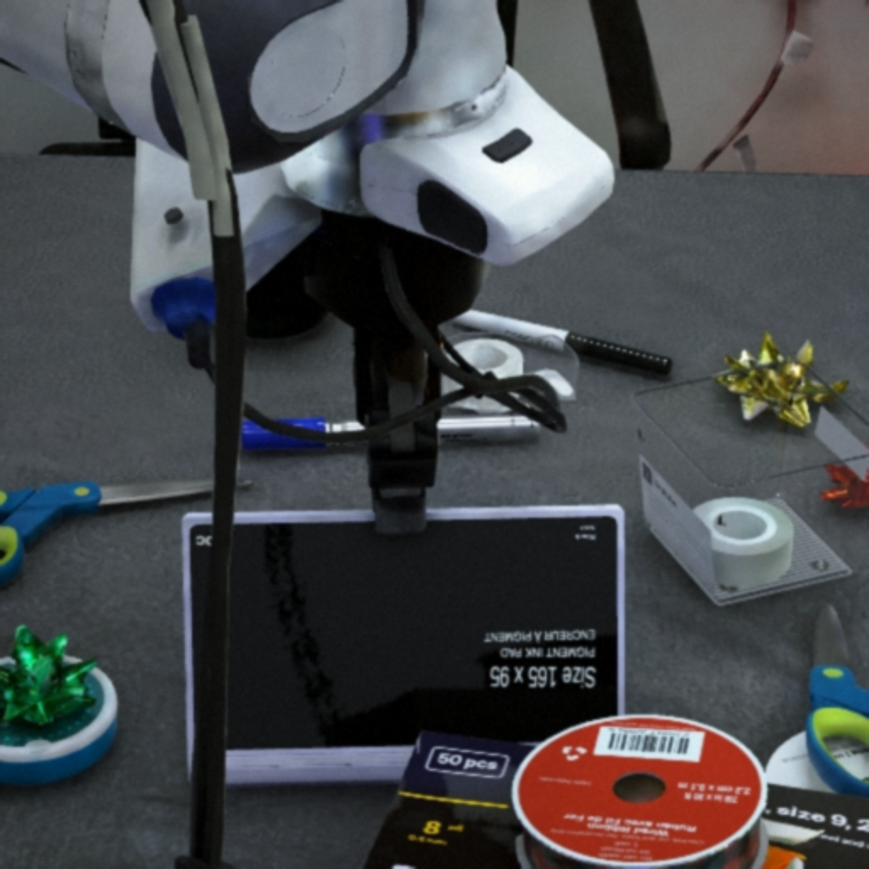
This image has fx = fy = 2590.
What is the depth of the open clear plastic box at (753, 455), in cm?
135.8
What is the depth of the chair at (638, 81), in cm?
222.7
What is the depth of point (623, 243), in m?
1.609
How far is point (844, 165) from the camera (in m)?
2.983
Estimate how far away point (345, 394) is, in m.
1.446
